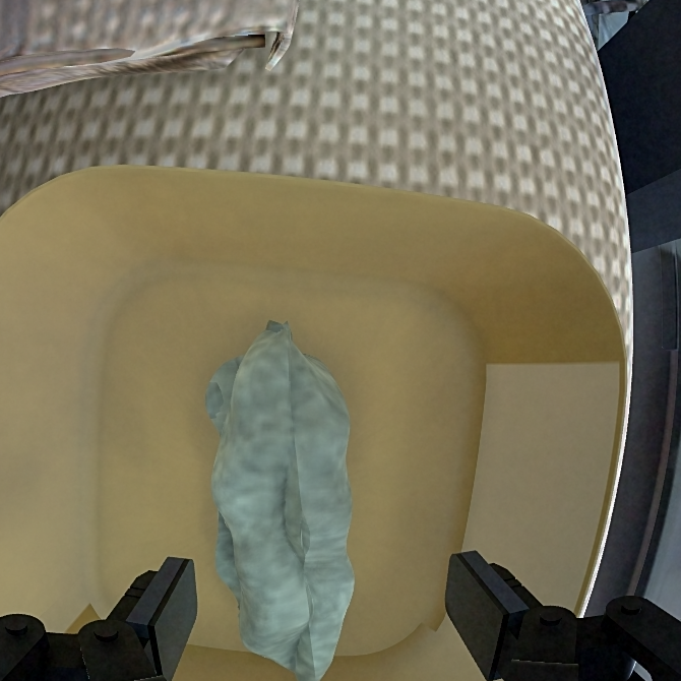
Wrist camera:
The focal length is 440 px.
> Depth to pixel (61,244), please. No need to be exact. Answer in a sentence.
The depth is 0.11m.
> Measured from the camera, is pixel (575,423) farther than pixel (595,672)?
Yes
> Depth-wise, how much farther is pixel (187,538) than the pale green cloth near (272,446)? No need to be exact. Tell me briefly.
Estimated 0.03m.
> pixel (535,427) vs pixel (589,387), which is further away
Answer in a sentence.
Pixel (535,427) is more distant.
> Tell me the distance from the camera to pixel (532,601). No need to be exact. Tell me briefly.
Looks like 0.09m.
